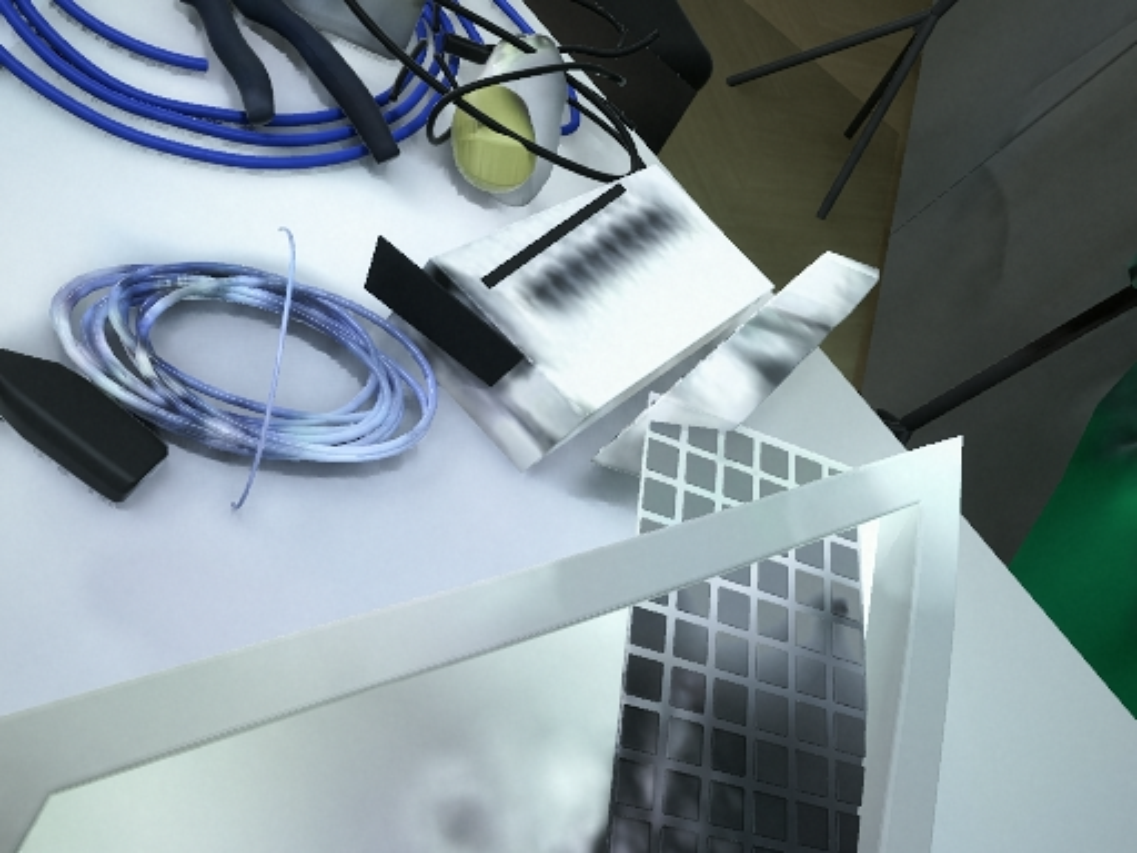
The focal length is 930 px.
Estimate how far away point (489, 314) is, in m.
0.392
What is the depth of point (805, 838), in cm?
35.2
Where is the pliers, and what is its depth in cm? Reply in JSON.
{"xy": [316, 49], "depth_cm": 45.7}
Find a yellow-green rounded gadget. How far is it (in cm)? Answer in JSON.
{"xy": [474, 143], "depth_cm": 46.4}
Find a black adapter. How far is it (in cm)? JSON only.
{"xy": [45, 405], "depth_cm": 31.8}
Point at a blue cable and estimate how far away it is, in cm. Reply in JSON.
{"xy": [176, 114], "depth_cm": 41.4}
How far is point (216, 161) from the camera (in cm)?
41.6
